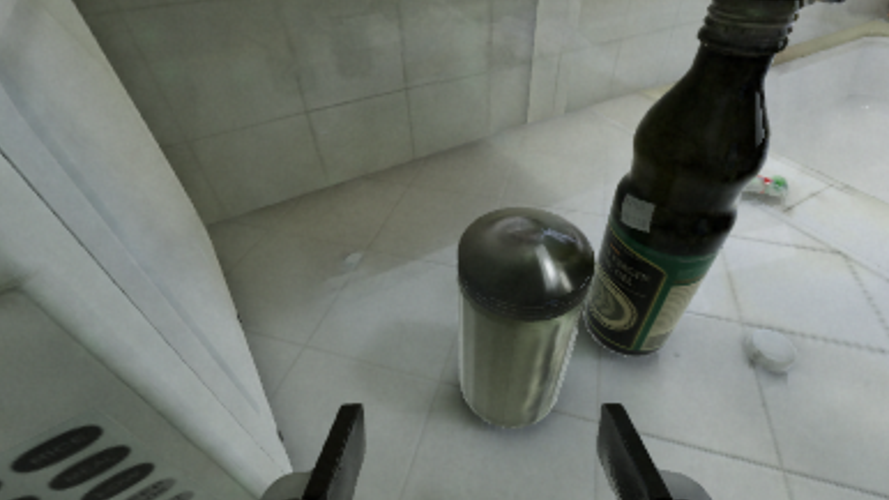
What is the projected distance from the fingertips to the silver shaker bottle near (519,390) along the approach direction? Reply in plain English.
Approximately 6.4 centimeters.
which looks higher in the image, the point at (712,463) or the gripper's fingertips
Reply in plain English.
In the image, the gripper's fingertips appear higher than the point at (712,463).
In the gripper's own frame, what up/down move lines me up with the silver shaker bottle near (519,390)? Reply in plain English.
Move 4.5 centimeters down.
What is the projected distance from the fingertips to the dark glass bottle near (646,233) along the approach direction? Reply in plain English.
Approximately 8.6 centimeters.
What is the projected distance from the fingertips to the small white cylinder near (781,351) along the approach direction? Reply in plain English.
Approximately 12.5 centimeters.
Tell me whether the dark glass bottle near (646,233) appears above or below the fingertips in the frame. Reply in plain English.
The dark glass bottle near (646,233) appears above the fingertips in the frame.
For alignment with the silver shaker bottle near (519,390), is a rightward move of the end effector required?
yes
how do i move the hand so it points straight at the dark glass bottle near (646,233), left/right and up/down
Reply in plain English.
Correction is 9.4 centimeters right and 4.0 centimeters up.
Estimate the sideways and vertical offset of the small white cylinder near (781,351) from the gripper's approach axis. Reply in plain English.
You'd move 22.0 centimeters right and 6.1 centimeters down.
